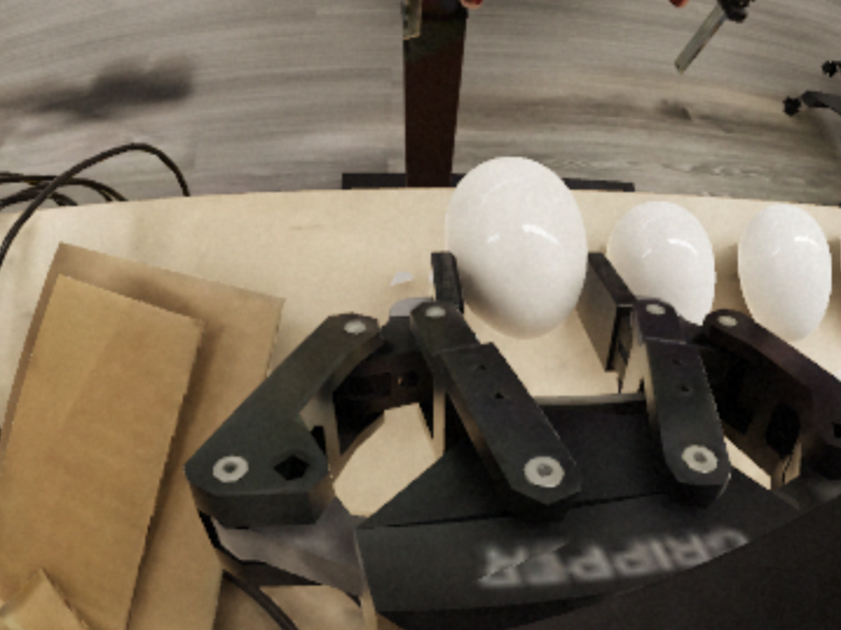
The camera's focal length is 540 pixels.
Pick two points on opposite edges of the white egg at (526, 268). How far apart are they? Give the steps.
Actual size ≈ 5.6 cm
Edges: (488, 162), (550, 333)
Size in the image = sqrt((550 - 488)^2 + (333 - 162)^2) = 182 px
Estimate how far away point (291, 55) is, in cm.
133.7
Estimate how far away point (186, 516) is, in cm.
17.3
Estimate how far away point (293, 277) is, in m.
0.222
